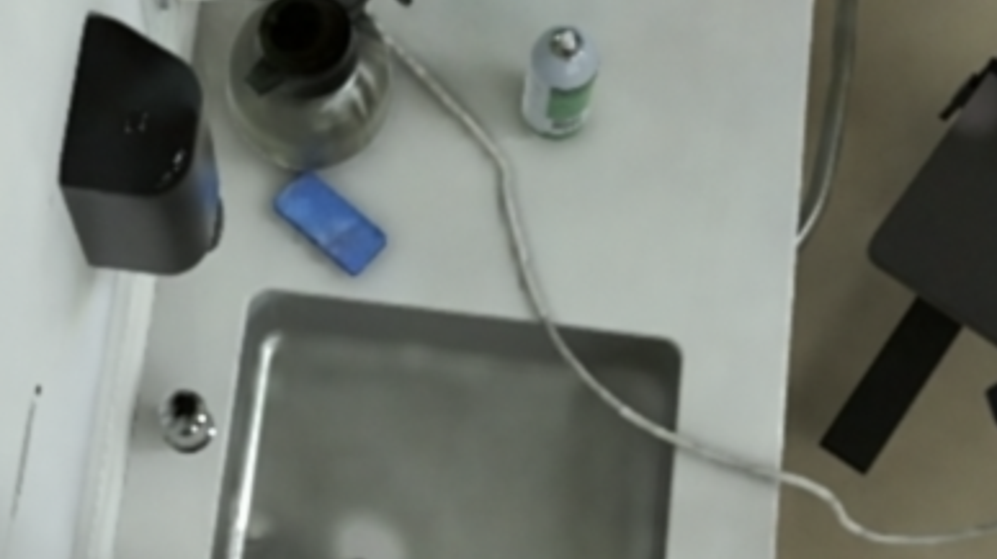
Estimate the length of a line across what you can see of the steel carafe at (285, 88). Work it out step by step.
Physical size ≈ 16.5 cm
Edge pixels: (229, 110), (386, 50)
Apparent size = √((386 - 229)² + (110 - 50)²) = 168 px
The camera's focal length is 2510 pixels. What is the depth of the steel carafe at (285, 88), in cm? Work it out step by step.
Distance = focal length · physical size / apparent size = 2510 · 16.5 / 168 = 246.5 cm
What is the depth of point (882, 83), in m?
3.418
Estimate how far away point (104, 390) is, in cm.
228.6
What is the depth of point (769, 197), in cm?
247.0
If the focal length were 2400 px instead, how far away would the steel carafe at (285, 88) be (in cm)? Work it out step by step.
Distance = focal length · physical size / apparent size = 2400 · 16.5 / 168 = 235.7 cm
